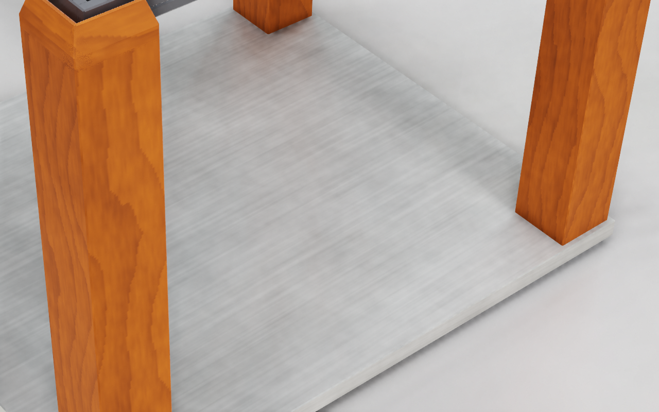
Query: Pixel [566, 248] or pixel [224, 38]: which one is farther away from the camera?
Result: Pixel [224, 38] sits farther back.
Query: the depth at pixel [518, 138]?
Result: It's roughly 486 millimetres from the lens.
Query: Are the camera and pixel [165, 142] separated by more than 1000 millimetres?
Result: No.
Query: What's the depth to pixel [314, 255]?
Result: Around 430 millimetres.
Query: Depth ordering question: pixel [115, 286] in front of pixel [542, 207] relative to the camera?
Result: Yes.
